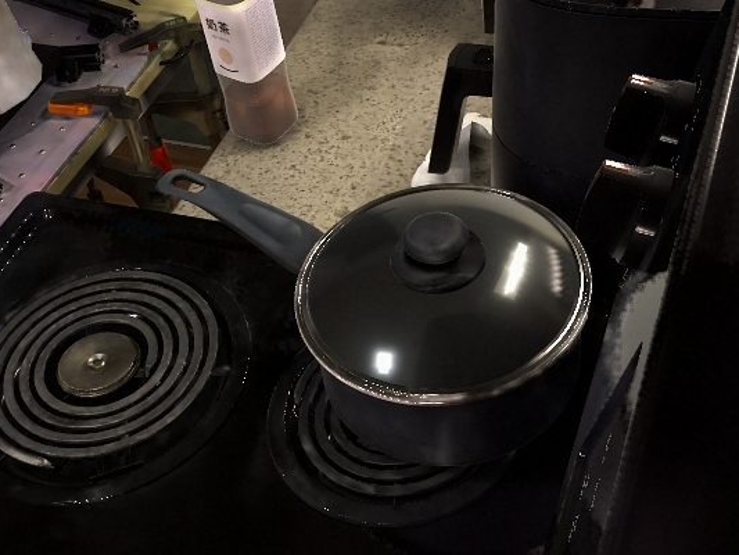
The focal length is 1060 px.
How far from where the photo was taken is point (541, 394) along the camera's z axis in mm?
664

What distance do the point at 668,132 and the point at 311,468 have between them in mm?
333

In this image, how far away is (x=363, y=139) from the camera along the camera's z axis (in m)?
1.053

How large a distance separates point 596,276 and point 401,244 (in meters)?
0.188

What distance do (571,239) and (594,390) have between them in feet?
0.631

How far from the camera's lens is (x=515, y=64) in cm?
71.5

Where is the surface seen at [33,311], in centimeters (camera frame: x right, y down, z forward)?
(-27.0, 2.7, 85.5)

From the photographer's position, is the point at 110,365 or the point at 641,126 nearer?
the point at 641,126

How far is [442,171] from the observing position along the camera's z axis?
0.934 m

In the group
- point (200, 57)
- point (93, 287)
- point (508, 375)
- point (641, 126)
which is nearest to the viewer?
point (641, 126)

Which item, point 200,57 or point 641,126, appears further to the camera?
point 200,57

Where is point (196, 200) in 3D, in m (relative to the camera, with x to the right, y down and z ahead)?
(-0.128, -0.057, 0.782)

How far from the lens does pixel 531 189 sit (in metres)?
0.773

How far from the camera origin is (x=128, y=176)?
1254 mm

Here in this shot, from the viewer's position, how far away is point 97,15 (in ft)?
4.263

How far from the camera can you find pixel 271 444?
0.740m

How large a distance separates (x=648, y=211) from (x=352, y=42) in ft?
2.340
